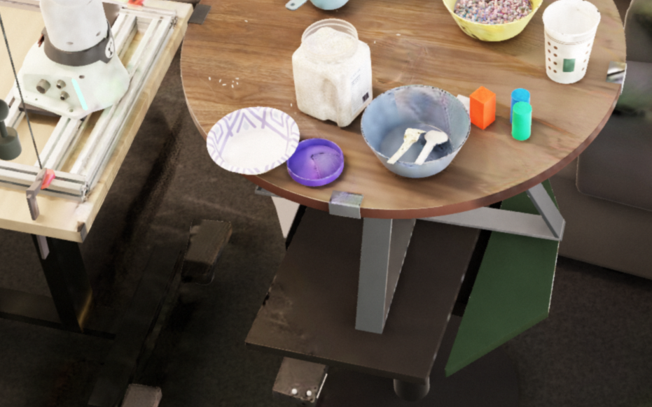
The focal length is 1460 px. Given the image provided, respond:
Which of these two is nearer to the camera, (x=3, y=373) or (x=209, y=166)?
(x=3, y=373)

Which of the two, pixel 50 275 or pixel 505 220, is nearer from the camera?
pixel 505 220

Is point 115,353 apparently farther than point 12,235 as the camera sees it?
No

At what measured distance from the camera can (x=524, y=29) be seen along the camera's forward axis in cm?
252.2

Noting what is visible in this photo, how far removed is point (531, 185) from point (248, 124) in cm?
47.3

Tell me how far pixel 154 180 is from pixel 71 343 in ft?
1.775

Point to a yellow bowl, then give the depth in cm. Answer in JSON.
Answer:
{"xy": [492, 33], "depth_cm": 246.5}

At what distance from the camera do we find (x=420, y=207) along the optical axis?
2.269 metres

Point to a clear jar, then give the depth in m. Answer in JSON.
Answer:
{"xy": [346, 80], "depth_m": 2.317}

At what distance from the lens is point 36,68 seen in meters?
2.729

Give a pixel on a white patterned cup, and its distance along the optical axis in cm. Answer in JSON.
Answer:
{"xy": [583, 20], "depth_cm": 240.4}

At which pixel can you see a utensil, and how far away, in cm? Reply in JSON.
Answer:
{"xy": [411, 137], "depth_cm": 232.3}

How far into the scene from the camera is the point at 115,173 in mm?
2723

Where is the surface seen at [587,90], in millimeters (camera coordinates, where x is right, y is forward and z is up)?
(432, 2413, 187)

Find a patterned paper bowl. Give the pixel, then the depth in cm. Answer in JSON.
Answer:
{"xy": [244, 133], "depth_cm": 239.5}

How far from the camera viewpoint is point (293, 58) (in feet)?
7.676

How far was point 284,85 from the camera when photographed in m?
2.469

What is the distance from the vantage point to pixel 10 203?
8.720 ft

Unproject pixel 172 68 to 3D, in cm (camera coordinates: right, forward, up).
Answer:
(-43.1, 410.0, 37.9)

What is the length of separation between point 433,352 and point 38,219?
0.749 meters

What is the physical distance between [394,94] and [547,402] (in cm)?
117.6

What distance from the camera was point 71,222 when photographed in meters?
2.620
